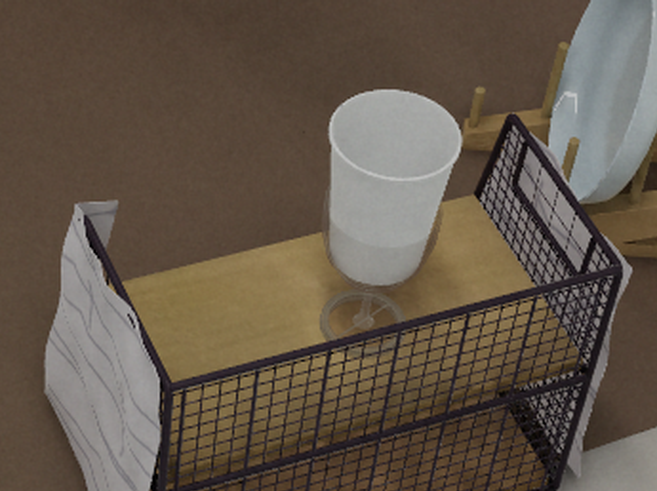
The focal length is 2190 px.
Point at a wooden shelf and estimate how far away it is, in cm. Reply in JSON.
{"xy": [298, 427], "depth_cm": 135.6}
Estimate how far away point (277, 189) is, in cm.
169.5
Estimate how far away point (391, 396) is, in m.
1.348
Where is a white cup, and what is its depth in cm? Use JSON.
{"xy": [402, 143], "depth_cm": 133.7}
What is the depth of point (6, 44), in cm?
178.9
